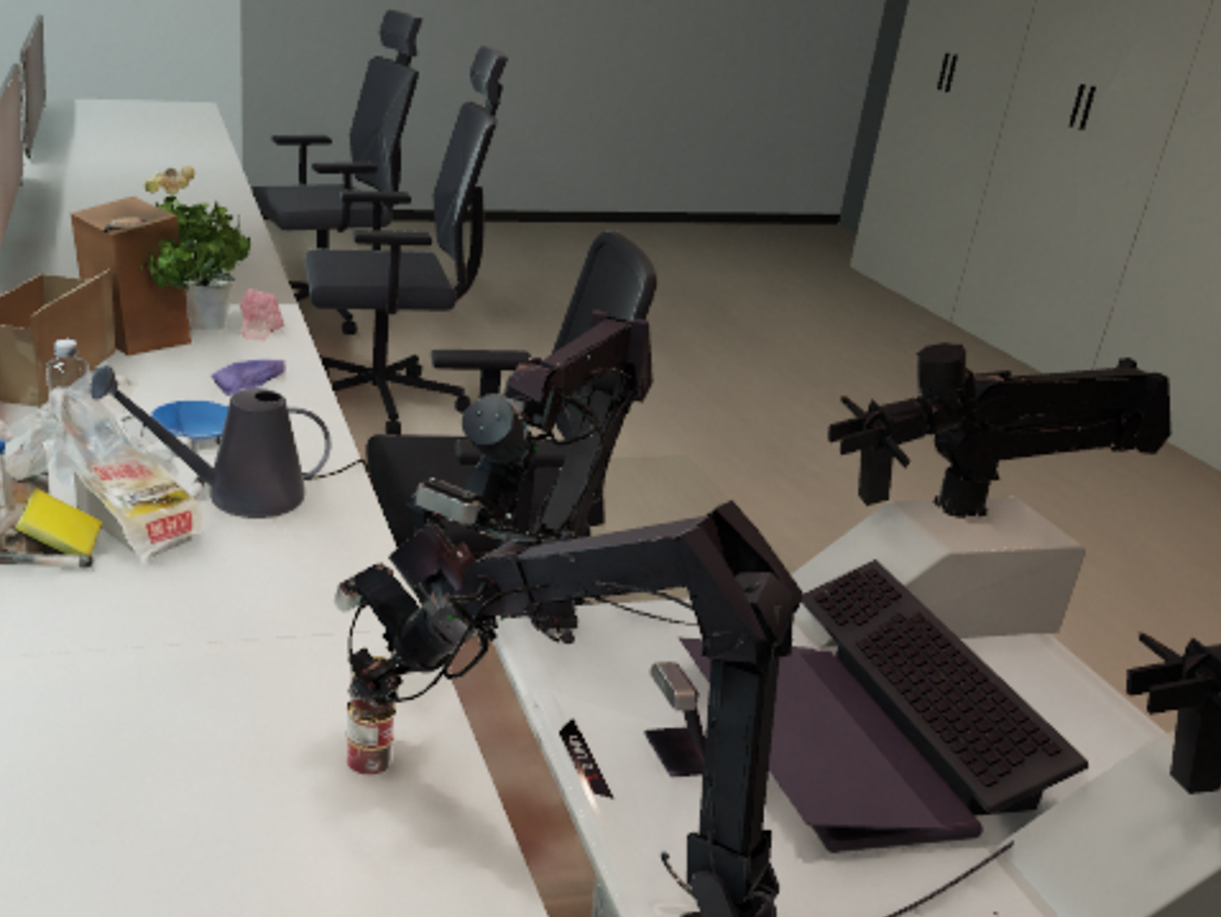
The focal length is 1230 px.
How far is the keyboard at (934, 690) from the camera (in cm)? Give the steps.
Actual size ≈ 13.0 cm
Opposite edges: (897, 727), (974, 651)
Size in the image = √((974 - 897)² + (727 - 651)²) = 108 px
Depth = focal length · actual size / size in the image = 1230 · 13.0 / 108 = 148.1 cm
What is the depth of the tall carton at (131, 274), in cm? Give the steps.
Actual size ≈ 32.0 cm
Opposite edges: (120, 199), (144, 352)
Size in the image = √((144 - 120)² + (352 - 199)²) = 155 px
Depth = focal length · actual size / size in the image = 1230 · 32.0 / 155 = 253.9 cm
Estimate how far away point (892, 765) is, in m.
1.409
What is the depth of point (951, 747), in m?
1.381
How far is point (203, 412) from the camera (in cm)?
222.8
